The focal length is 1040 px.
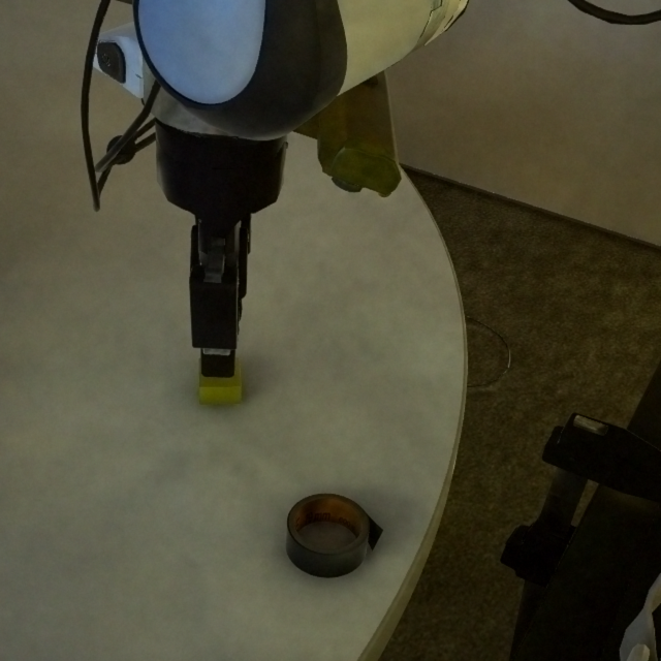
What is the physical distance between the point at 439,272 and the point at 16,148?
424 millimetres

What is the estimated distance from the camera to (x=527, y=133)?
91.62 inches

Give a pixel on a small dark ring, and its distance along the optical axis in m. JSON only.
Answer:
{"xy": [345, 506], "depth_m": 0.626}

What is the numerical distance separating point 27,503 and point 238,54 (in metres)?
0.345

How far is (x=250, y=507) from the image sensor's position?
0.644 m

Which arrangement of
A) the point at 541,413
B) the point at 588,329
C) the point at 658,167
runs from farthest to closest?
the point at 658,167 > the point at 588,329 > the point at 541,413

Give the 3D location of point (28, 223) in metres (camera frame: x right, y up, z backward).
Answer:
(-0.256, 0.090, -0.884)

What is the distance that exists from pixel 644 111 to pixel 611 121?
7.4 cm

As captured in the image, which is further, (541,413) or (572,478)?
(541,413)

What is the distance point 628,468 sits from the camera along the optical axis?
61.1 cm

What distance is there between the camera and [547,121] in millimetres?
2288

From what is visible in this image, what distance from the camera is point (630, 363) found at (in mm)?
1974

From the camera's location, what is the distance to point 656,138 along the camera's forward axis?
2.188m

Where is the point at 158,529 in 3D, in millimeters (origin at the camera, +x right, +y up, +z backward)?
(-103, -119, -625)

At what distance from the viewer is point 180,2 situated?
40.8cm

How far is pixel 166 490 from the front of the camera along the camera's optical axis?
0.651 meters

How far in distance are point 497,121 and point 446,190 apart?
0.671 feet

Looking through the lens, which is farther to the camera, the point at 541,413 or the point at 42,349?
the point at 541,413
